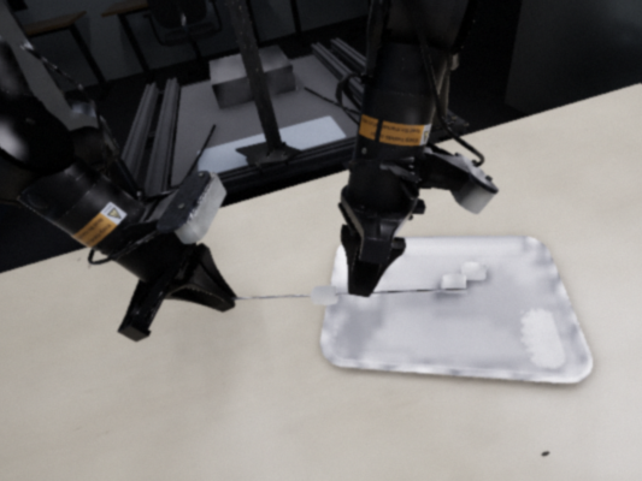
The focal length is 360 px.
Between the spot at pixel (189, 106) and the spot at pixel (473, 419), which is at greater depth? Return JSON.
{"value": "spot at pixel (189, 106)"}

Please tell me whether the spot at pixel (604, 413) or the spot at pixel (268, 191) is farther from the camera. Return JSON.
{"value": "spot at pixel (268, 191)"}

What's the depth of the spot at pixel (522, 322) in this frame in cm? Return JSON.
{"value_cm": 37.8}

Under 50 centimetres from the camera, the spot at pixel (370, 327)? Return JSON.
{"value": true}

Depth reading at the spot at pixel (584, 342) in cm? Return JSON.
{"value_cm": 34.4}

